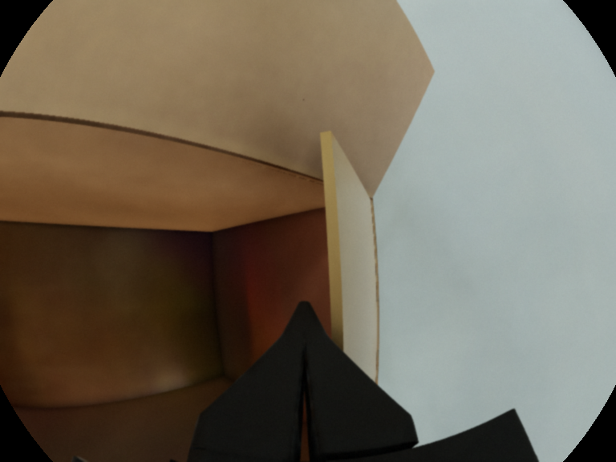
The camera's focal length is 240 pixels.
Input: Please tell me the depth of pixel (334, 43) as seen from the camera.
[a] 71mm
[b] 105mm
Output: b
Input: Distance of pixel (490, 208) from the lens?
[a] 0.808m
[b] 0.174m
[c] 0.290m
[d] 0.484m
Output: c
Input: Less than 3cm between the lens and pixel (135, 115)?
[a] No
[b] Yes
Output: a
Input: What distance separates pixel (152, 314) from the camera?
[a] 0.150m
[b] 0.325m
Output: b
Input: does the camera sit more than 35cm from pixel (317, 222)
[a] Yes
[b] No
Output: b
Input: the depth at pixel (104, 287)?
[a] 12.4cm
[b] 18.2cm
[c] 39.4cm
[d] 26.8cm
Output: d
